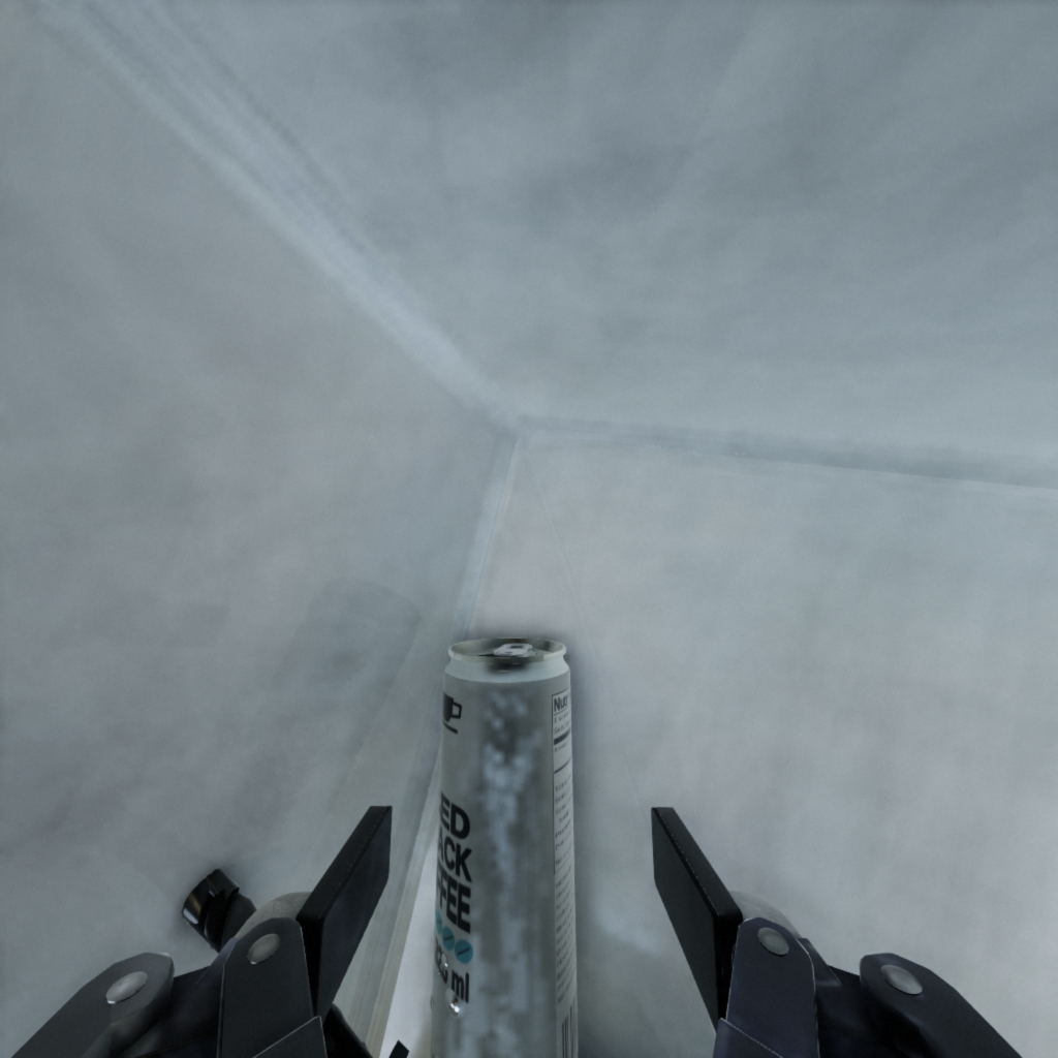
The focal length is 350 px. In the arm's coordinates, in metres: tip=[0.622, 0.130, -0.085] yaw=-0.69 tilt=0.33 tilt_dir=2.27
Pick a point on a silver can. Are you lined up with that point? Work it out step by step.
Silver can: pixel (484, 951)
Going straight down, the gripper lands at: (537, 801)
Offset right in the image ~ -0.016 m
Offset up in the image ~ -0.045 m
Image right, in the arm's axes = (cos(yaw), sin(yaw)) = (cos(-0.69), sin(-0.69)) = (0.771, -0.637)
Image up, in the arm's axes = (-sin(yaw), cos(yaw)) = (0.637, 0.771)
Move = offset right * image right + offset up * image up = -0.016 * (0.771, -0.637) + (-0.045) * (0.637, 0.771) = (-0.041, -0.025) m
Goal = tip + move = (0.622, 0.130) + (-0.041, -0.025) = (0.581, 0.105) m
Distance to move = sqrt((-0.041)**2 + (-0.025)**2) = 0.048 m
Lined up (within 0.02 m)? 0.048 >= 0.02, so no
